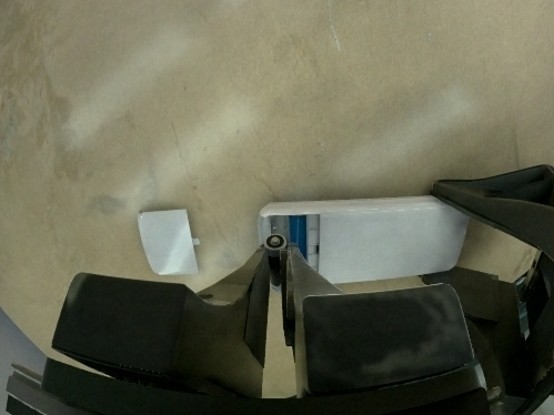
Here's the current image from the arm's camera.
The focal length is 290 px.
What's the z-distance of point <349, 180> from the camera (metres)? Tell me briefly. Around 0.165 m.
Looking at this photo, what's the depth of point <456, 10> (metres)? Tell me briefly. Approximately 0.119 m.
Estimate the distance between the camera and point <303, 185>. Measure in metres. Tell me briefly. Roughly 0.167 m.
